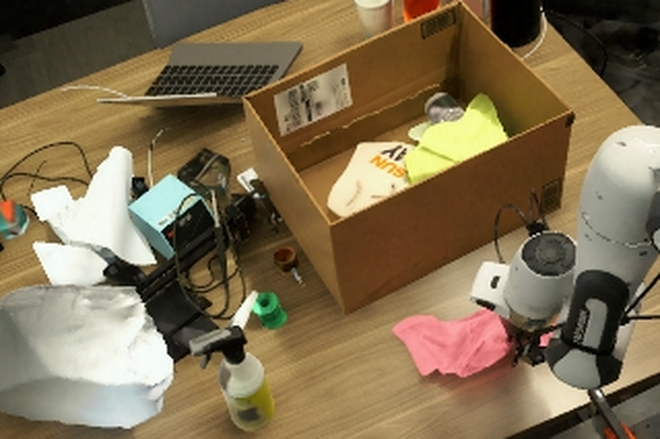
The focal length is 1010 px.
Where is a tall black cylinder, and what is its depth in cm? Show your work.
Pixel: (516, 17)
Edge pixels: (489, 1), (540, 0)
Size in pixels = √((540 − 489)² + (1 − 0)²) = 51 px
Physical size ≈ 10.6 cm
Distance from the camera = focal length × physical size ÷ size in pixels = 1010 × 10.6 ÷ 51 = 209.9 cm
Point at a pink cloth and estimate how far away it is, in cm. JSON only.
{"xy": [436, 343], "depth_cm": 174.7}
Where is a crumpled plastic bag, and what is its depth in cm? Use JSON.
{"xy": [44, 355], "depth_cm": 160.6}
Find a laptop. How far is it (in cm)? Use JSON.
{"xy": [182, 79], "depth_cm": 226.2}
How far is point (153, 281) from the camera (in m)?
1.881
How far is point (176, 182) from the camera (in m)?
1.974
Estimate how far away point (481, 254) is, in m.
1.857
